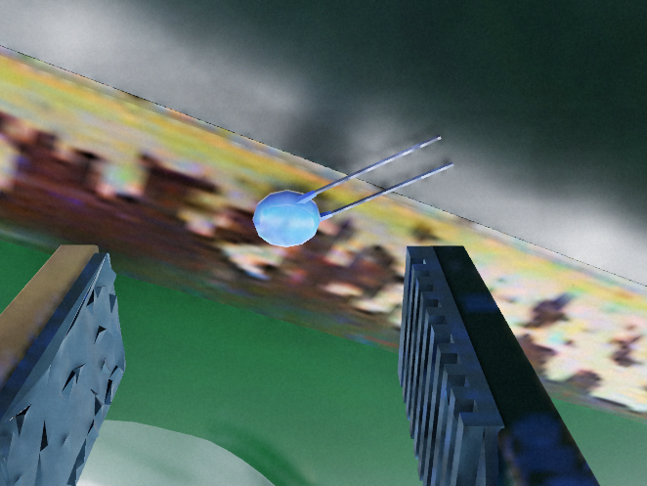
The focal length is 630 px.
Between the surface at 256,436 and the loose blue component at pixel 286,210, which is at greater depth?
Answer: surface at 256,436
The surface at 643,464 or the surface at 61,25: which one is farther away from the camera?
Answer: surface at 643,464
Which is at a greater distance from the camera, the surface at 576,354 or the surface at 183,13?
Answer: surface at 576,354
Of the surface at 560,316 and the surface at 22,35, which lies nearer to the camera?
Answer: surface at 22,35
